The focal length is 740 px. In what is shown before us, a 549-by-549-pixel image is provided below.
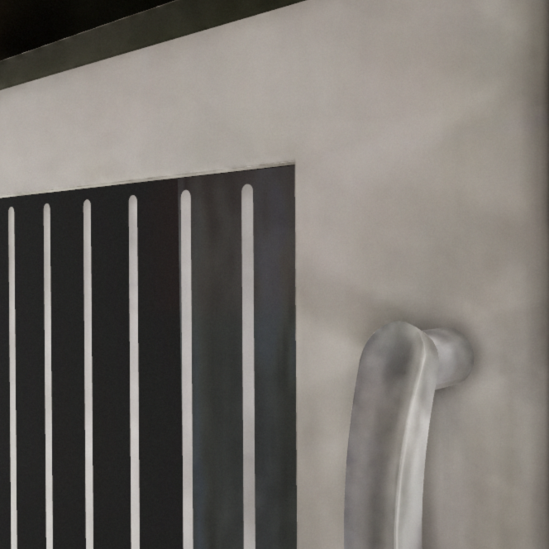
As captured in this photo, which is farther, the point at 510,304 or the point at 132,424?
the point at 132,424

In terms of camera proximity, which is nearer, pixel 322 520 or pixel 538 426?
pixel 538 426

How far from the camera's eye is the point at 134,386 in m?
0.290

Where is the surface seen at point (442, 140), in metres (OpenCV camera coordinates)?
(0.043, -0.034, 0.186)

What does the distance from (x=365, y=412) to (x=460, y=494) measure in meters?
0.040

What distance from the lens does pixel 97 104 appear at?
11.47 inches

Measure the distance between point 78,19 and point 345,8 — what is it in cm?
30.5

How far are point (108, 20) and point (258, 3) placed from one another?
281 millimetres

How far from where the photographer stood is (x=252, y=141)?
233 mm

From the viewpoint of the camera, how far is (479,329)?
0.180 m

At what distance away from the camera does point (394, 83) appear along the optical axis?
0.195 meters

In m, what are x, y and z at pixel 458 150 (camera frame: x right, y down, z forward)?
(0.046, -0.031, 0.183)

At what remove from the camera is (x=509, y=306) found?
174 millimetres

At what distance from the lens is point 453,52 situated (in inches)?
7.20

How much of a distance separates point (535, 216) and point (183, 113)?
13.3cm

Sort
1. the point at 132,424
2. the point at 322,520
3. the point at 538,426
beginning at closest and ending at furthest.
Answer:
the point at 538,426
the point at 322,520
the point at 132,424

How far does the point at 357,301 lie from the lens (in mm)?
206

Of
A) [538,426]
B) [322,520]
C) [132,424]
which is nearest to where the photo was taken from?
[538,426]

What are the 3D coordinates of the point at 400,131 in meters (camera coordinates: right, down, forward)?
(0.034, -0.038, 0.194)

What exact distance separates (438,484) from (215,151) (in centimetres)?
12.6

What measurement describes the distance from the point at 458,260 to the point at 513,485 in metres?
0.056

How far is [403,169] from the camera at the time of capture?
0.194 metres
